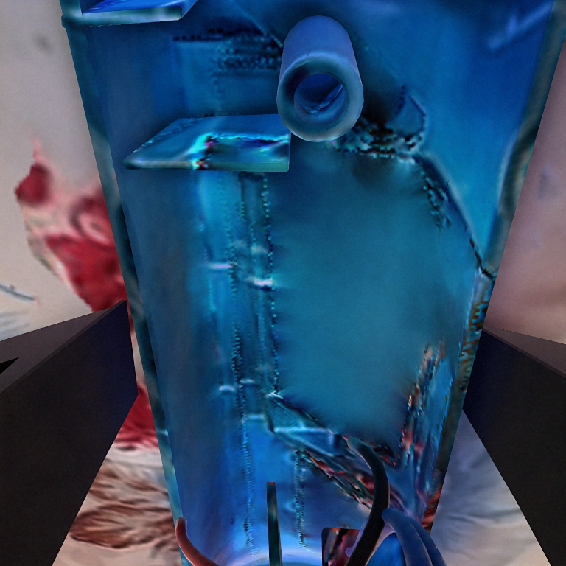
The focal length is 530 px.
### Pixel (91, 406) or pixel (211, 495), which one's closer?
Pixel (91, 406)

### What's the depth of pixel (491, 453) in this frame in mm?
66 millimetres

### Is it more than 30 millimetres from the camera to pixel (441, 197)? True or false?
True

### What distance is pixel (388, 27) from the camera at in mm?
54 millimetres

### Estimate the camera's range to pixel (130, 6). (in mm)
42 millimetres

